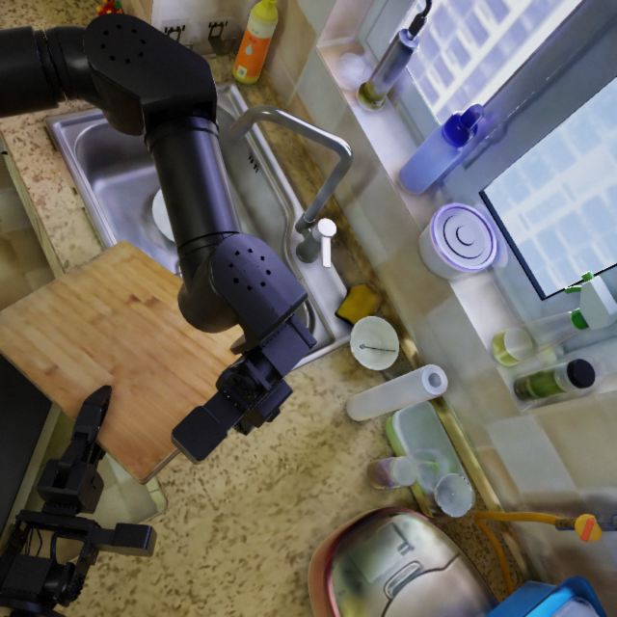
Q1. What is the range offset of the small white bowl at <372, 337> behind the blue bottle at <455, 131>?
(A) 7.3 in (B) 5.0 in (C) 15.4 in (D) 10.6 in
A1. D

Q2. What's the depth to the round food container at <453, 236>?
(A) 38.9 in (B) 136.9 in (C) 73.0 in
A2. A

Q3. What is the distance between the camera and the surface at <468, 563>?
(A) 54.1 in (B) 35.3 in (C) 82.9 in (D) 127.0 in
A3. B

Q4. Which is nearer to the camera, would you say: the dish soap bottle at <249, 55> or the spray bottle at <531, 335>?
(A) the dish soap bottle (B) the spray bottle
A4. B

